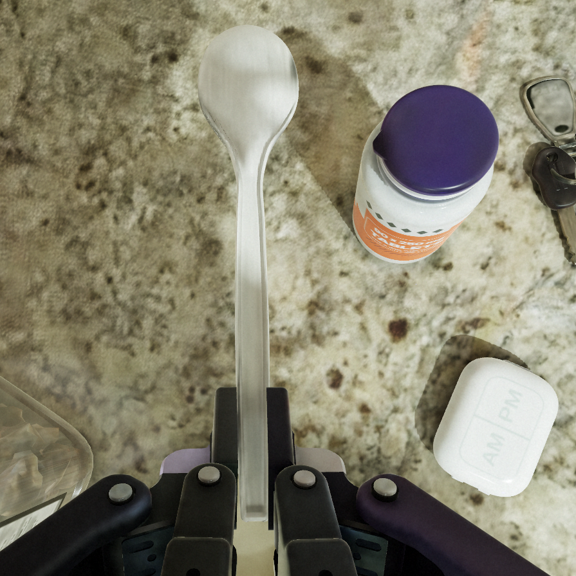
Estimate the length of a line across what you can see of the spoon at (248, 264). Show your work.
Physical size ≈ 16.3 cm
Endpoints: (248, 24), (248, 521)
Apparent size = 521 − 24 = 497 px
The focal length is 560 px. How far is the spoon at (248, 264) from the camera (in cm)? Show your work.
Distance from the camera = focal length × physical size / apparent size = 560 × 16.3 / 497 = 18.4 cm
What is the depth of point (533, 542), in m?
0.264
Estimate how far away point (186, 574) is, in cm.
9.8
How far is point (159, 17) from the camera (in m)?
0.338
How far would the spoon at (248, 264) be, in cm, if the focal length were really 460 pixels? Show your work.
Distance from the camera = focal length × physical size / apparent size = 460 × 16.3 / 497 = 15.1 cm
